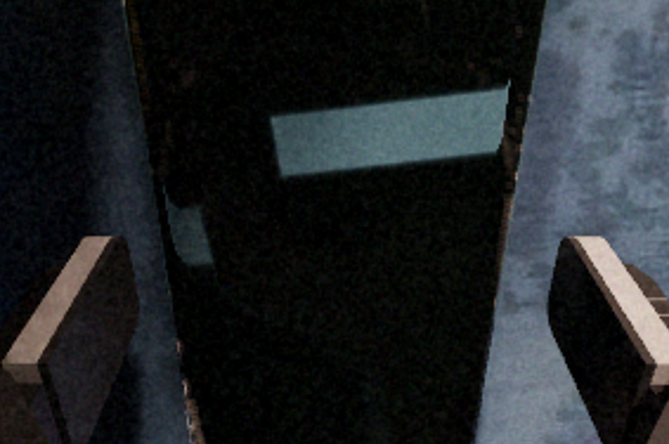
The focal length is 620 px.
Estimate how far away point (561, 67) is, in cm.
12.4
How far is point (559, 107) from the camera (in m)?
0.129
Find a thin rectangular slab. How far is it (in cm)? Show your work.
Position in the image: (365, 157)
Endpoints: (156, 214), (512, 214)
Span in pixels = 512 − 156 = 356 px
Actual span ≈ 7.5 cm
Distance = focal length × actual span ÷ span in pixels = 620 × 7.5 ÷ 356 = 13.1 cm
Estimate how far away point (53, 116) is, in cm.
12.8
